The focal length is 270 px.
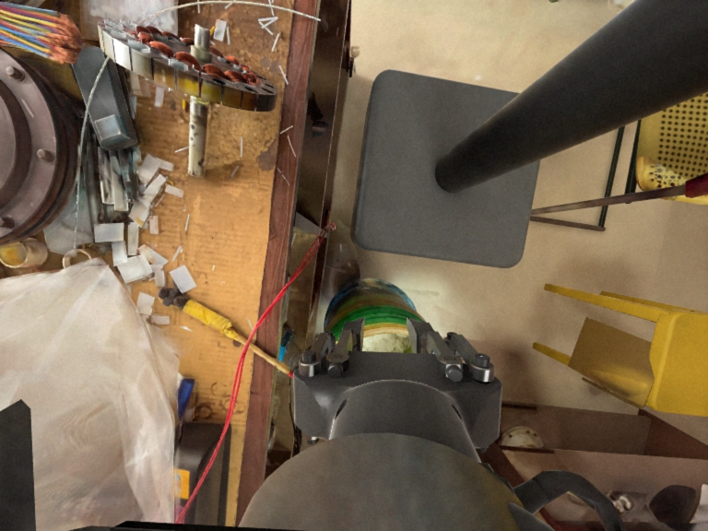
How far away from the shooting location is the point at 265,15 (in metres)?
0.29

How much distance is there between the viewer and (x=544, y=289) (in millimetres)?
1176

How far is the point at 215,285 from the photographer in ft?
1.03

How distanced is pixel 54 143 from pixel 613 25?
604 millimetres

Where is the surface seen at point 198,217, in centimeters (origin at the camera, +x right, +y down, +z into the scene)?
(-17.9, -5.6, 30.6)

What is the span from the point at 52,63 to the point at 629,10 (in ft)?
2.06

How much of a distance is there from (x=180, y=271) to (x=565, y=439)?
1.64 meters

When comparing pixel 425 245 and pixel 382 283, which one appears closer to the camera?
pixel 382 283

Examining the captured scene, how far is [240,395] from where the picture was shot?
0.33 metres

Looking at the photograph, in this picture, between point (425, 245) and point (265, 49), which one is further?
point (425, 245)

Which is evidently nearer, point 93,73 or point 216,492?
point 93,73

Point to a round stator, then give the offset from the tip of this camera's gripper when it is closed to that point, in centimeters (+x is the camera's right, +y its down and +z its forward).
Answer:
(207, 65), offset (-14.1, -20.4, -2.9)

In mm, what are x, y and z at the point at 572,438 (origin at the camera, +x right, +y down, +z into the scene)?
(983, 776, 1193)

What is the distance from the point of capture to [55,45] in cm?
23.5

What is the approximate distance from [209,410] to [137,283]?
0.17m

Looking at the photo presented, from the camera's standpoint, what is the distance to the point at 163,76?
187 millimetres

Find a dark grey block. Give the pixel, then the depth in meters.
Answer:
(102, 107), 0.271 meters

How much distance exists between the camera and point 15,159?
0.24 m

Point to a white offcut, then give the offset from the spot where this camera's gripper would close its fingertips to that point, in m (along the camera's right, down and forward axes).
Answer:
(183,280), offset (-0.226, -0.031, 0.074)

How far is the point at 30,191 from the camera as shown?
0.25 m
